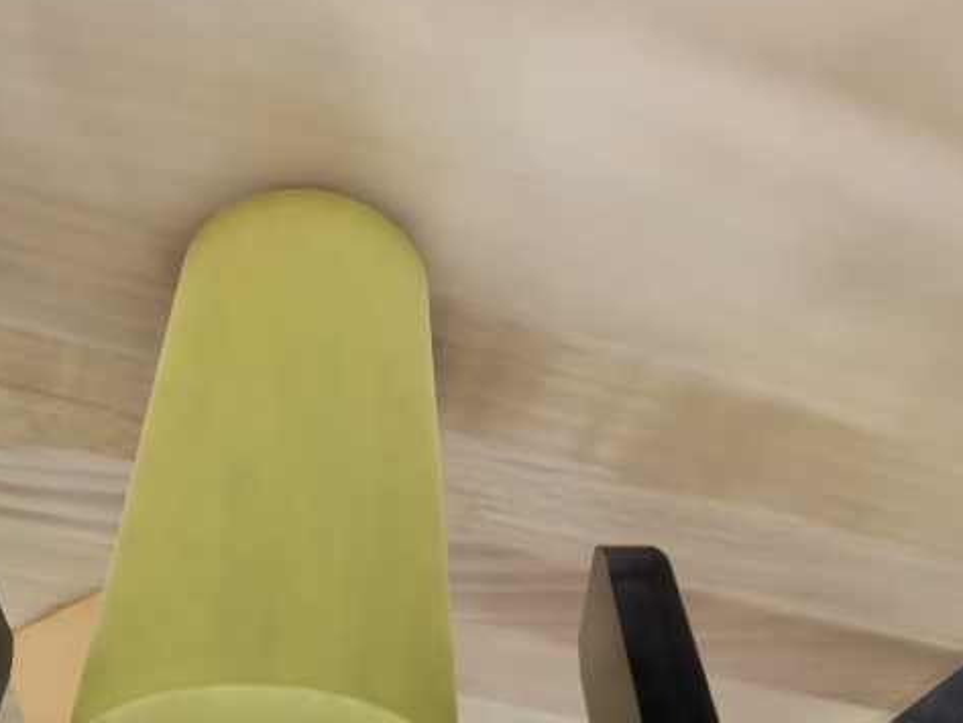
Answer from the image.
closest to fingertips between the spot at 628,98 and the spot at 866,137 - The spot at 628,98
